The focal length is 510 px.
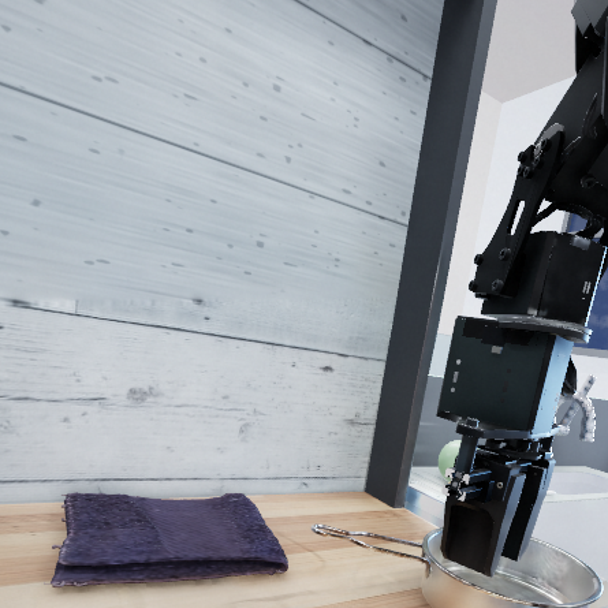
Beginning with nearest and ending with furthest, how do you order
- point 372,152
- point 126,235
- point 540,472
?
1. point 540,472
2. point 126,235
3. point 372,152

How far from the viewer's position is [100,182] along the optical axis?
0.347m

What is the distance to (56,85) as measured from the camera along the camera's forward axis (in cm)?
34.1

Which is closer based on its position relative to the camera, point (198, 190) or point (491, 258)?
point (491, 258)

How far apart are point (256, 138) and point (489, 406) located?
254mm

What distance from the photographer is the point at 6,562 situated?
239mm

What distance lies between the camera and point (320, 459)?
406 mm

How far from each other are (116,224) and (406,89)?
0.239 m

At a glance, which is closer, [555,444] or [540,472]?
[540,472]

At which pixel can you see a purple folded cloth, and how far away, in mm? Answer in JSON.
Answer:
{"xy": [200, 543], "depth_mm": 260}

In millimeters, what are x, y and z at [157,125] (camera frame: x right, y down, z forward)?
(-80, -92, 362)

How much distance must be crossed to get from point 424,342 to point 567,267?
0.201 m

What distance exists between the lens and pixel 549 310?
0.650 ft

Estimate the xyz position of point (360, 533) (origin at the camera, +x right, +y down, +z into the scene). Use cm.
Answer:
(3.1, 12.4, 24.8)

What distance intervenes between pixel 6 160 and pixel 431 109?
0.290 metres

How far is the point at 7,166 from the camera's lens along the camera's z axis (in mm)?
328

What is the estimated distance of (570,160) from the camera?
0.197 metres

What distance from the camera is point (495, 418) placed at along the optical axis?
0.658 feet
